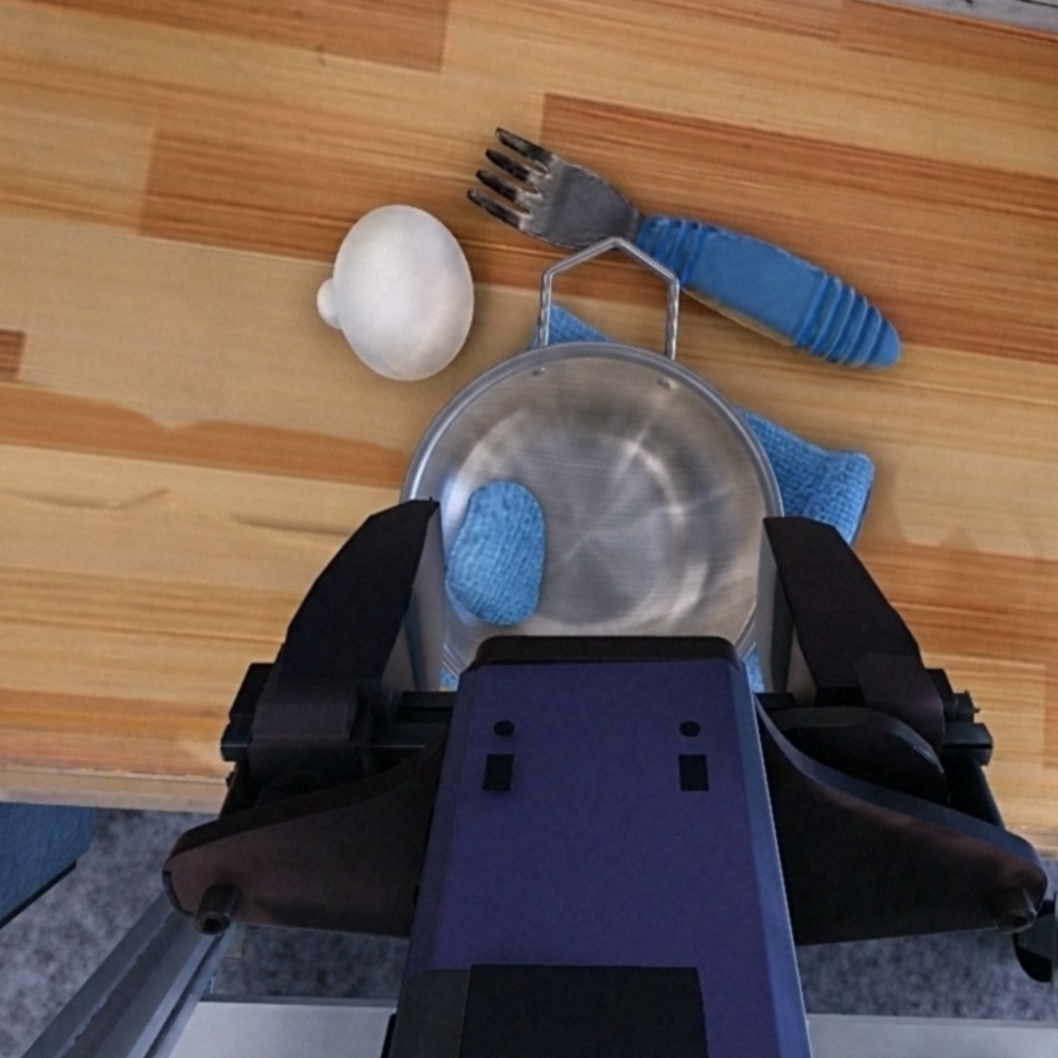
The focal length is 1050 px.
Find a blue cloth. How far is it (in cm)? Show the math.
Pixel: (511, 543)
Opposite edges: (485, 620), (506, 481)
Span in the image = √((506 − 485)² + (620 − 481)²) = 141 px
True span ≈ 3.8 cm
Distance from the camera = focal length × true span / span in the image = 1050 × 3.8 / 141 = 28.3 cm
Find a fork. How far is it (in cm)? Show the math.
Pixel: (718, 254)
Opposite edges: (533, 189), (900, 348)
Span in the image = √((900 − 533)² + (348 − 189)²) = 400 px
True span ≈ 11.7 cm
Distance from the camera = focal length × true span / span in the image = 1050 × 11.7 / 400 = 30.7 cm
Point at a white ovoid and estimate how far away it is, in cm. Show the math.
Pixel: (416, 261)
Opposite edges: (346, 236), (460, 349)
Span in the image = √((460 − 346)² + (349 − 236)²) = 161 px
True span ≈ 4.2 cm
Distance from the camera = focal length × true span / span in the image = 1050 × 4.2 / 161 = 27.4 cm
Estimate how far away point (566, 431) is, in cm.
29.1
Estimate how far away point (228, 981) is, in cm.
74.7
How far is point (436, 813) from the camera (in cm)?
9.1
